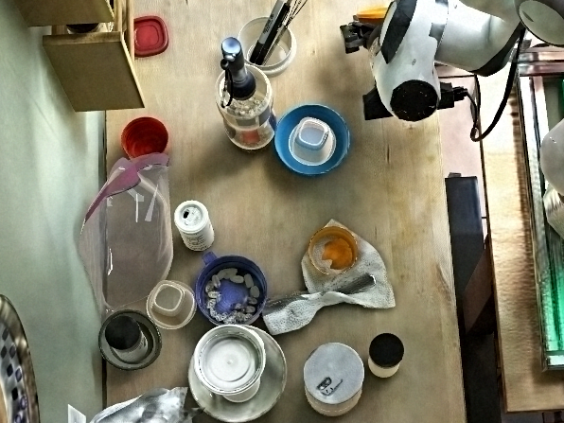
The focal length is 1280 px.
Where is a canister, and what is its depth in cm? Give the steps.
Position in the image: (324, 379)
Opposite edges: (304, 379), (363, 379)
Apparent size = 363 − 304 = 59 px
Actual size ≈ 8.2 cm
Depth = focal length × actual size ÷ apparent size = 1280 × 8.2 ÷ 59 = 177.9 cm
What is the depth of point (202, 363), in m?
1.712
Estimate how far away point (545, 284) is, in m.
1.973
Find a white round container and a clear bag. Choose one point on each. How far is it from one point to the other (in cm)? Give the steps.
White round container: at (217, 361), depth ≈ 171.3 cm
Clear bag: at (117, 220), depth ≈ 178.6 cm
Difference across the image ≈ 24.0 cm
Depth difference = 178.6 − 171.3 = 7.3 cm
Distance = √(difference across the image² + depth difference²) = √(24.0² + 7.3²) = 25.1 cm
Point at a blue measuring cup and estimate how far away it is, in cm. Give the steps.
Position in the image: (211, 265)
Opposite edges: (195, 285), (266, 297)
Apparent size = √((266 − 195)² + (297 − 285)²) = 72 px
Actual size ≈ 10.8 cm
Depth = focal length × actual size ÷ apparent size = 1280 × 10.8 ÷ 72 = 192.0 cm
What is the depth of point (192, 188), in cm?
198.5
